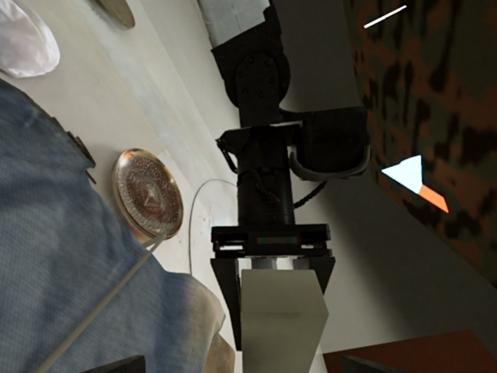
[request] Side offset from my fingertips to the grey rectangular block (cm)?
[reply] 3.0 cm to the right
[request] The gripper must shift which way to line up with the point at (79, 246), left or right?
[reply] left
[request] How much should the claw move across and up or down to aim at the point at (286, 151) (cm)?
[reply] 4.9 cm to the right and 14.0 cm up
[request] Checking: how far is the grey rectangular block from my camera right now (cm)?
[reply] about 13.0 cm
